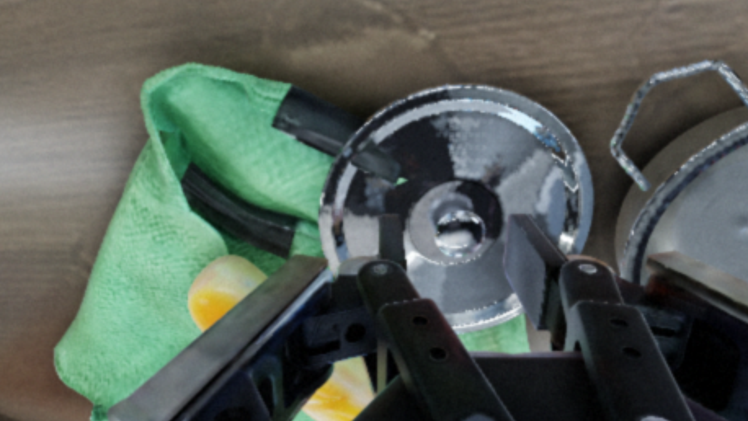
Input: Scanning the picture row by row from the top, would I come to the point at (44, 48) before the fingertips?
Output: Yes.
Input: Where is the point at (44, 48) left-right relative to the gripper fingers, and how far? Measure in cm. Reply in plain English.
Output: The TCP must translate sideways to align with the point at (44, 48), by 15.3 cm left.
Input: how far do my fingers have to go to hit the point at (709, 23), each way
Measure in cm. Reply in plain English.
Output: The hand-frame displacement from the fingertips to the point at (709, 23) is 7.5 cm right, 6.9 cm up and 1.0 cm forward.
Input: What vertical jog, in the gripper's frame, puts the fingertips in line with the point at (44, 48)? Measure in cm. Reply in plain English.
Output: Aligning the fingers with the point at (44, 48), as seen in the wrist camera, takes a vertical move of 5.9 cm up.
